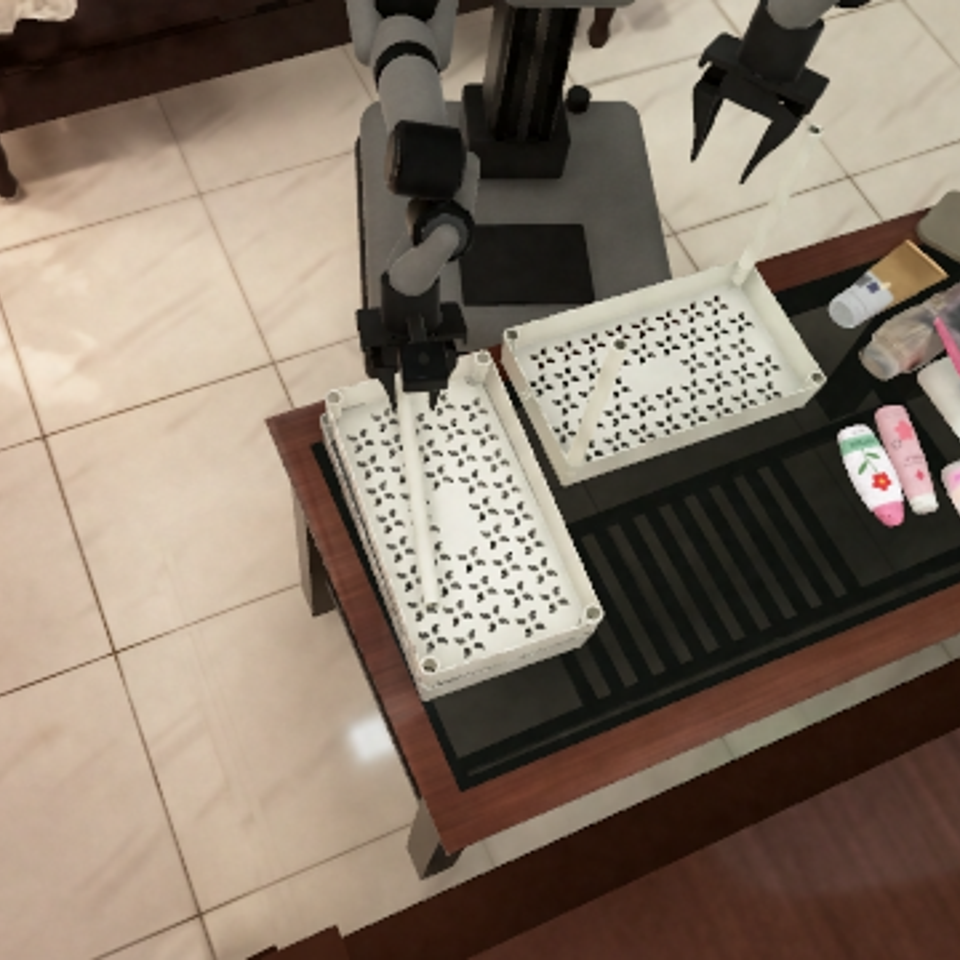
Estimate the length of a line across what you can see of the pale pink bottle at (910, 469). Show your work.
True size ~ 13.2 cm
Edge pixels: (887, 405), (926, 511)
Apparent size = sqrt((926 - 887)**2 + (511 - 405)**2) = 113 px
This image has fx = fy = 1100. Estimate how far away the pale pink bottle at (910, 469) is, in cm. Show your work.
Depth = focal length * true size / apparent size = 1100 * 13.2 / 113 = 128.5 cm
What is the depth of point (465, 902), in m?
1.160
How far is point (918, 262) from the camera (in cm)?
139.3
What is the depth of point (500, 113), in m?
1.618
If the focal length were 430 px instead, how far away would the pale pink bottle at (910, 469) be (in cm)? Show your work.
Depth = focal length * true size / apparent size = 430 * 13.2 / 113 = 50.2 cm
